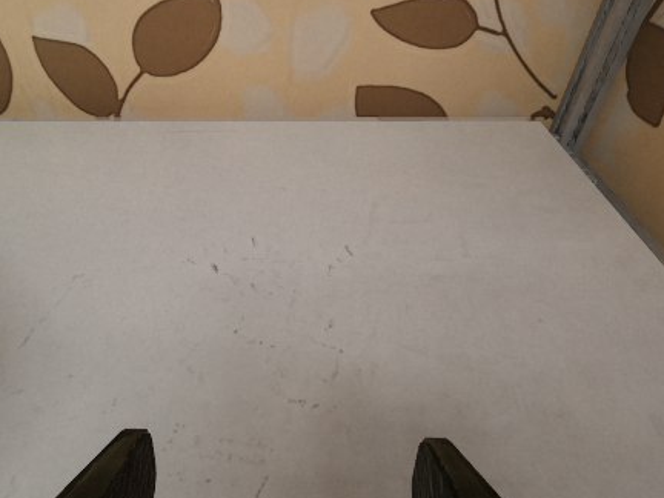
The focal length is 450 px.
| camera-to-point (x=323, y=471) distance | 23.1 cm |
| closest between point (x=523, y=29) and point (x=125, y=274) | point (x=125, y=274) |
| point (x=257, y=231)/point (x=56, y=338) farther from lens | point (x=257, y=231) |
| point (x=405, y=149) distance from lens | 44.7 cm |
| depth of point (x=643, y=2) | 43.1 cm |
